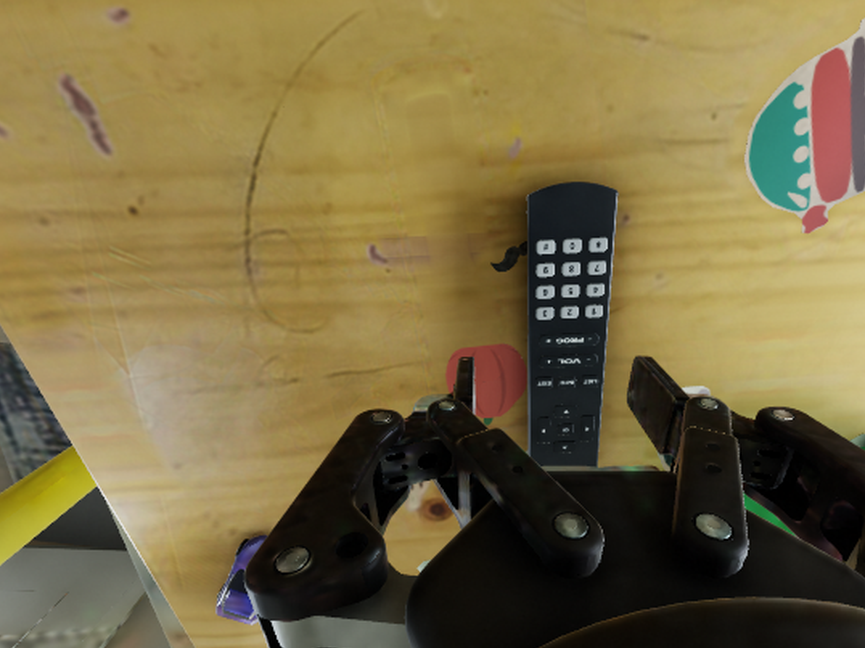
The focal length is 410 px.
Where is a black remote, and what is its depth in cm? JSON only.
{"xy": [578, 219], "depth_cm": 17.1}
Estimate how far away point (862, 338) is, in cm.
21.0
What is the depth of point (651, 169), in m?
0.175
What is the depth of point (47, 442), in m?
1.412
